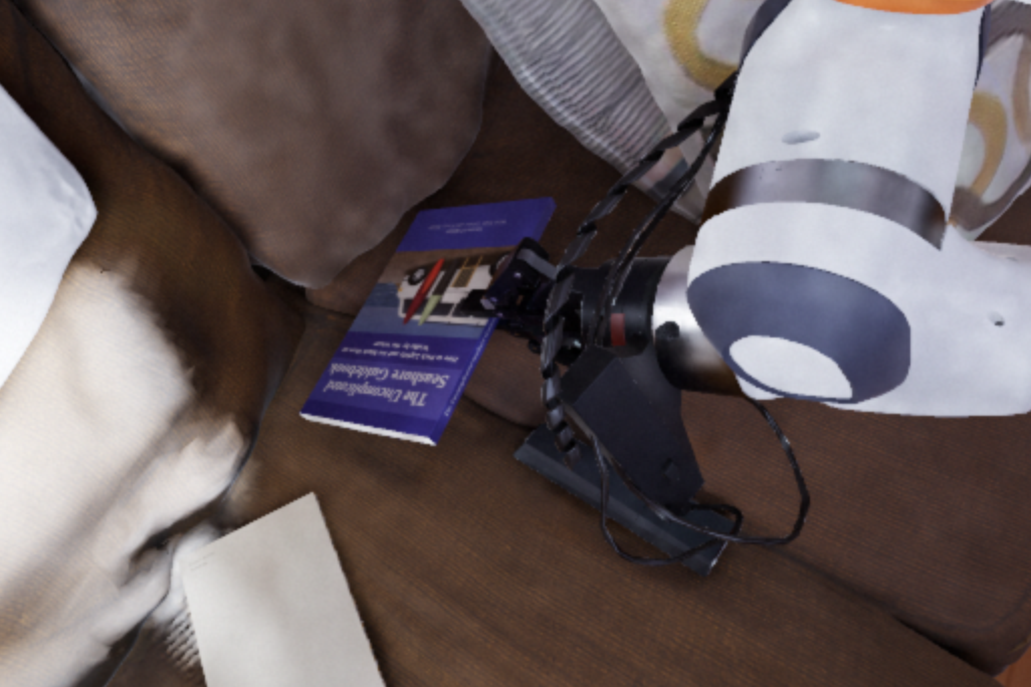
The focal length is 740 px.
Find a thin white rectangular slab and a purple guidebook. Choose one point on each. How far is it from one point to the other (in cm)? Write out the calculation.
Thin white rectangular slab: at (294, 635), depth: about 55.6 cm
Purple guidebook: at (415, 320), depth: about 60.7 cm
Offset across the image: about 25.5 cm
Depth offset = 60.7 - 55.6 = 5.1 cm
Distance = sqrt(offset across the image^2 + depth offset^2) = sqrt(25.5^2 + 5.1^2) = 26.0 cm
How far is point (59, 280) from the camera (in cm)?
45.6
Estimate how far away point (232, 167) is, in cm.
57.8
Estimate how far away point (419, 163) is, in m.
0.707
